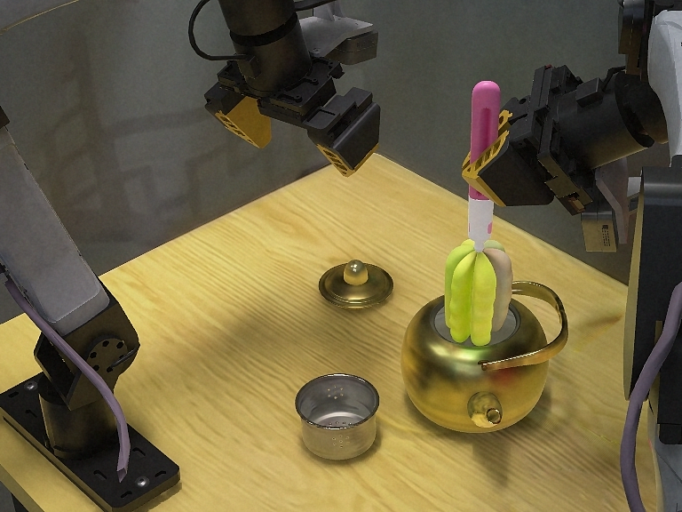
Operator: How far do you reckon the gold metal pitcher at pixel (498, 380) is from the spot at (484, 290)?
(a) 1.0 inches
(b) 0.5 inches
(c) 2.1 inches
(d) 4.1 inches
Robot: d
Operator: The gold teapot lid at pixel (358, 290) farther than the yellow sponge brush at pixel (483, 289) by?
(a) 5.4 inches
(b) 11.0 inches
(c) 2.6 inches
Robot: b
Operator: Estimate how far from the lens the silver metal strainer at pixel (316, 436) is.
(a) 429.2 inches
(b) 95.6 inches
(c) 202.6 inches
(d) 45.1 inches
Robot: d
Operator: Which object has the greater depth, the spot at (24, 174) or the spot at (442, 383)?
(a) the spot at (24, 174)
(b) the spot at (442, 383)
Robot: b
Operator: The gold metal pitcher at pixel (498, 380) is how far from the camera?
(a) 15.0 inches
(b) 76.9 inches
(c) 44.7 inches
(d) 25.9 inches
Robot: c
